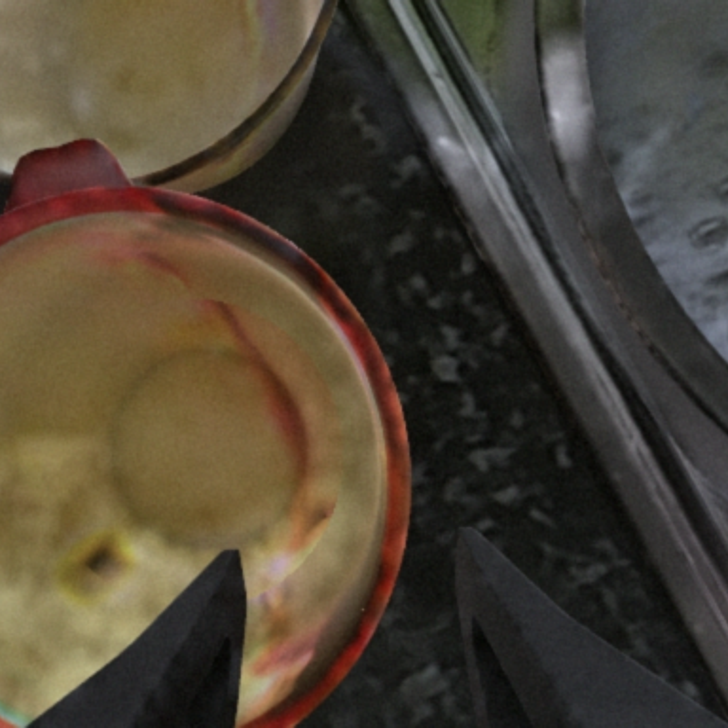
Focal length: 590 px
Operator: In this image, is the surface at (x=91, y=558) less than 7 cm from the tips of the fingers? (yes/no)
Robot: no
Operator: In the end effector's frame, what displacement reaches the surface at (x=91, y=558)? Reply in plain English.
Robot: Measured from the fingertips in the gripper's frame, the surface at (x=91, y=558) lies 7.5 cm left, 4.5 cm down and 4.9 cm forward.
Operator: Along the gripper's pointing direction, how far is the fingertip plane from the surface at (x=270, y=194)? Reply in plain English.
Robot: About 11.8 cm.
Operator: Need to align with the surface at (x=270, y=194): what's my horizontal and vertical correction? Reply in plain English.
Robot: 2.5 cm left and 4.8 cm up, then it's aligned.
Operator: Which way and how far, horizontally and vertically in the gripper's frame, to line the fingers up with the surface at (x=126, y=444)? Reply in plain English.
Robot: The sideways and vertical offset from the gripper's axis to the surface at (x=126, y=444) is 7.1 cm left and 2.3 cm down.
